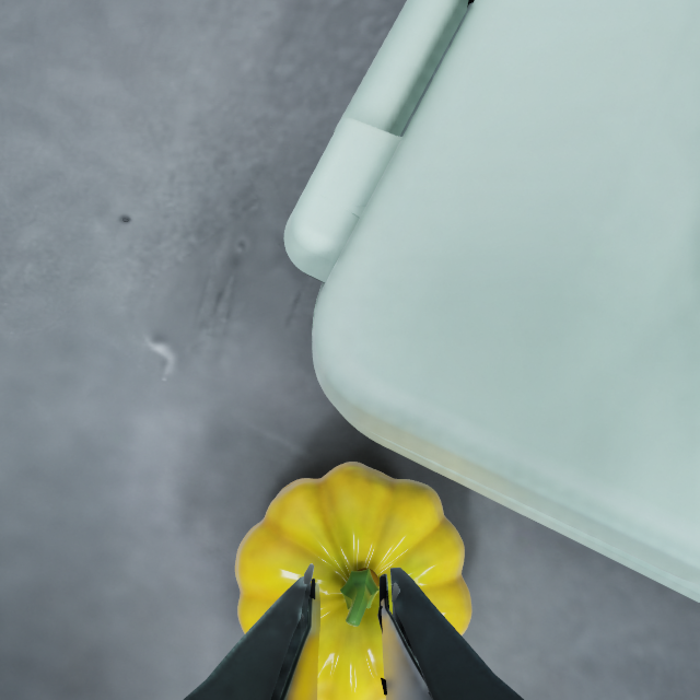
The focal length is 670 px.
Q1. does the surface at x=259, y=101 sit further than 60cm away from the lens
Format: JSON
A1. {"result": false}

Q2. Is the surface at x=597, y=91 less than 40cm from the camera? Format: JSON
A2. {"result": true}

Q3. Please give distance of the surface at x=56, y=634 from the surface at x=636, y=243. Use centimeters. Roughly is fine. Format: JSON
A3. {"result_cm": 25}

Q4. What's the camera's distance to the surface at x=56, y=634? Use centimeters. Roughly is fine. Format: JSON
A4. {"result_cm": 26}

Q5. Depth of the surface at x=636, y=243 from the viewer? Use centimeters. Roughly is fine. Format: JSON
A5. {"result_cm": 20}

